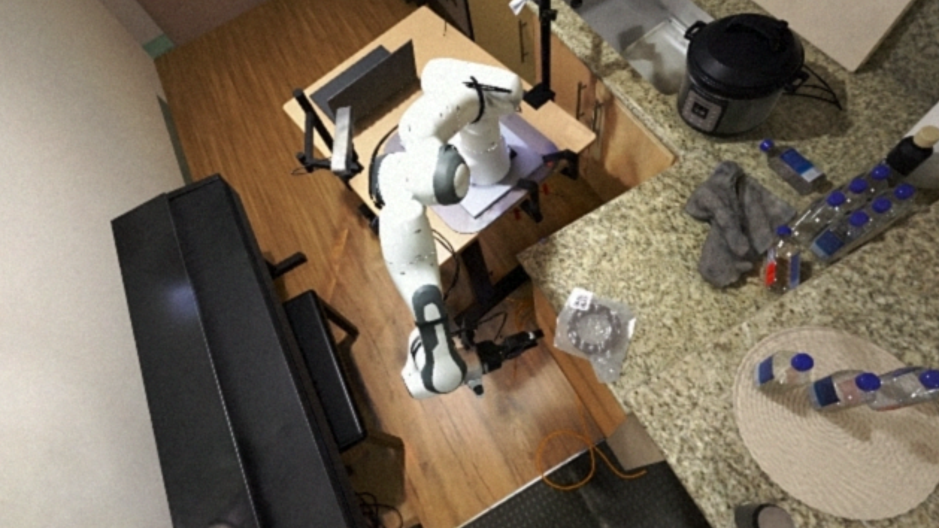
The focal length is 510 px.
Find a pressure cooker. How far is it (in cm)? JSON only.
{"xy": [714, 99], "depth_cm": 132.5}
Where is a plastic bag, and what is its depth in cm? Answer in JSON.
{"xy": [599, 333], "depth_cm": 126.1}
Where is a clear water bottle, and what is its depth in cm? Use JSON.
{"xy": [821, 396], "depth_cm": 97.3}
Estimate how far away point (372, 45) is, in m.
1.889
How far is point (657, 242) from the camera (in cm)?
135.9
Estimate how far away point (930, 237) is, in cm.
112.8
